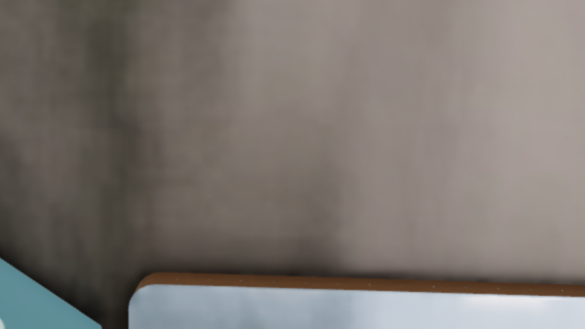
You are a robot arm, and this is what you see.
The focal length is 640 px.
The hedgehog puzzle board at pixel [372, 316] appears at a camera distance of 3.7 inches.
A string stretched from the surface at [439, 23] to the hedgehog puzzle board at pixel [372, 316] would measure 1.7 inches.
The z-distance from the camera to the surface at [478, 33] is 3.6 inches.
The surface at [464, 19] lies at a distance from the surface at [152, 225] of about 2.2 inches.
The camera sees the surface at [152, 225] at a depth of 3.8 inches.
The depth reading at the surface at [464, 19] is 3.6 inches.
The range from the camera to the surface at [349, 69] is 3.6 inches.
